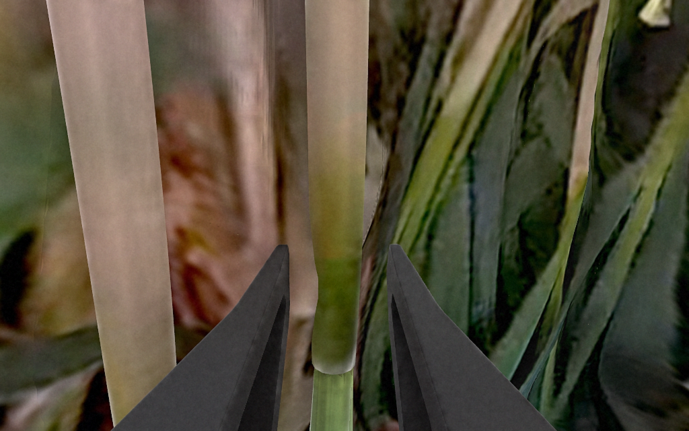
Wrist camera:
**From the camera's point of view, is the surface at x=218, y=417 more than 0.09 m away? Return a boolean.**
false

